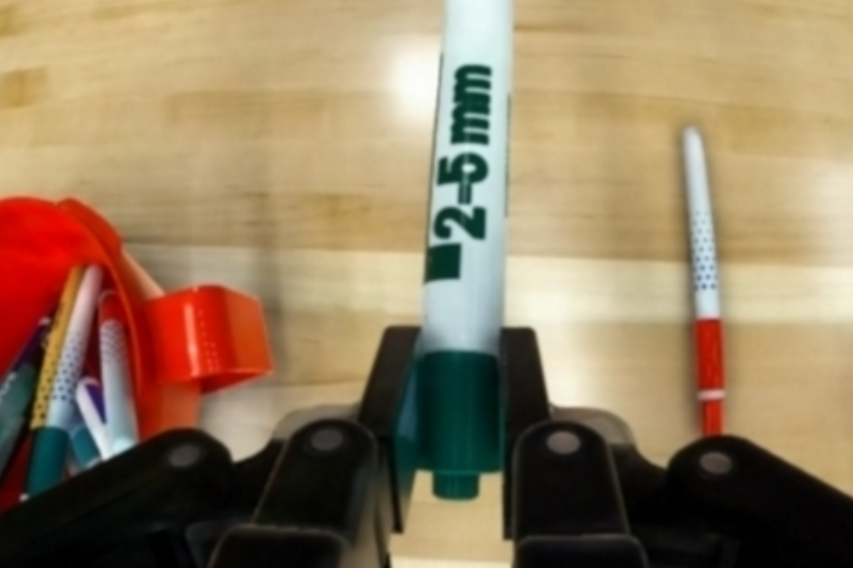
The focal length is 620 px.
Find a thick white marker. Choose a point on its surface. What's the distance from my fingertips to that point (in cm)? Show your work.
Where the fingertips would meet: pixel (459, 368), depth: about 12.0 cm
Thick white marker: pixel (456, 224), depth: about 12.2 cm
Ahead = object depth - fingertip depth = 12.2 - 12.0 = 0.2 cm
Right of the fingertips: about -0.1 cm
Down from the fingertips: about -2.8 cm
Distance = sqrt(ahead^2 + right^2 + down^2) = sqrt(0.2^2 + (-0.1)^2 + (-2.8)^2) = 2.8 cm
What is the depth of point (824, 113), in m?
0.276
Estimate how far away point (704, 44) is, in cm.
28.3
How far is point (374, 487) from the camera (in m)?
0.071
